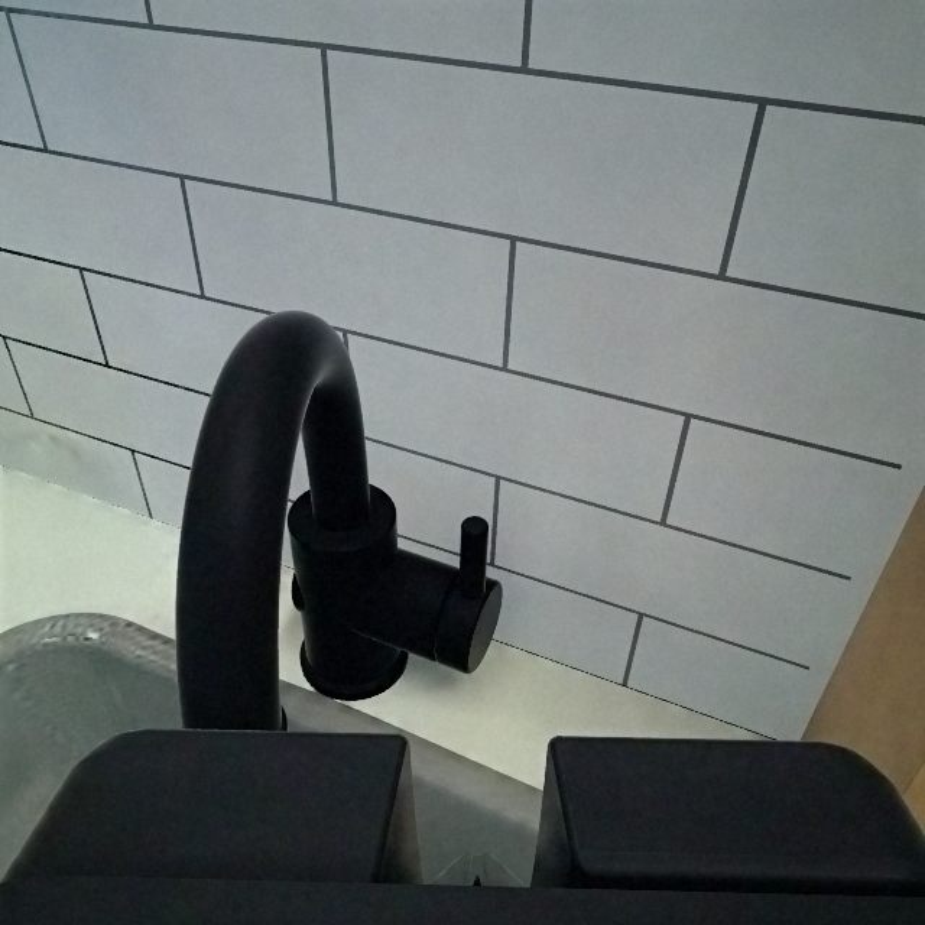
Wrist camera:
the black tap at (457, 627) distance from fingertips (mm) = 85
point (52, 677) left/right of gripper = left
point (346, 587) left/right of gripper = left
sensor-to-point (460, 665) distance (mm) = 232
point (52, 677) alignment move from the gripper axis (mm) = left 149; down 52
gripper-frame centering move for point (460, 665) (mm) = left 5; down 17
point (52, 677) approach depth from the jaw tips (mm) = 119
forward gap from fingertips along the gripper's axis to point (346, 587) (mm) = 93
